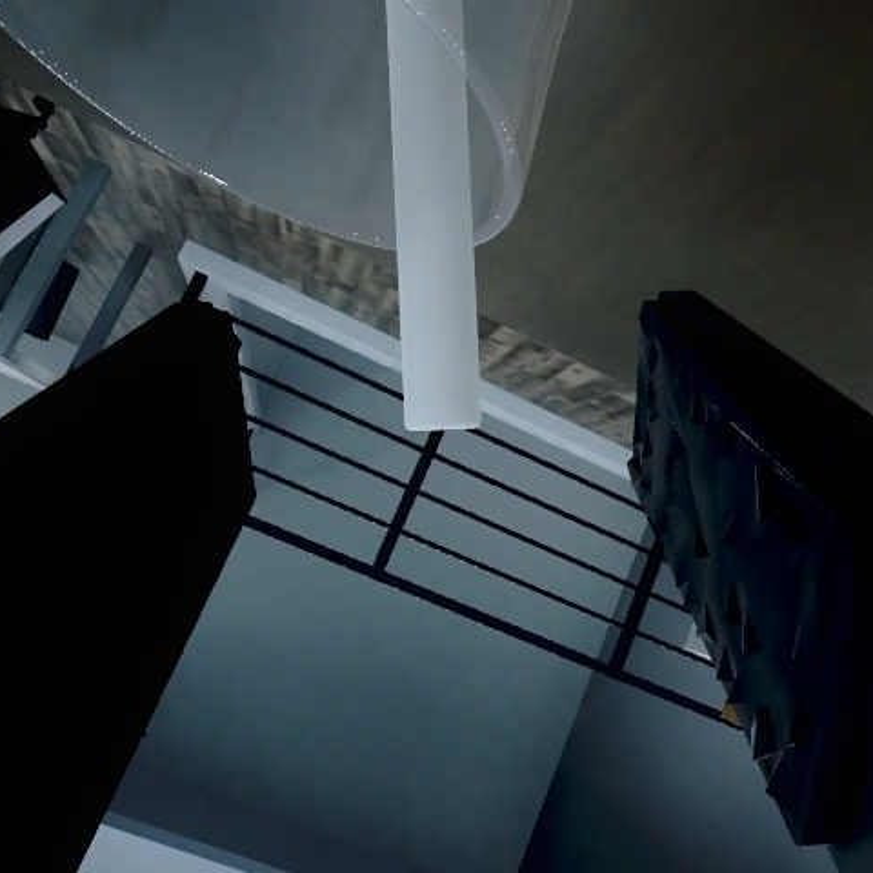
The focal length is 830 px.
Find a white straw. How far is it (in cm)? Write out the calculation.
Position in the image: (435, 246)
Opposite edges: (396, 216), (470, 212)
Apparent size = √((470 − 396)² + (216 − 212)²) = 74 px
Actual size ≈ 1.1 cm
Depth = focal length × actual size / apparent size = 830 × 1.1 / 74 = 12.3 cm
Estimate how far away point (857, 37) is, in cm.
19.4
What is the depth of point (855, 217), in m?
0.258
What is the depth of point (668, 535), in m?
0.080
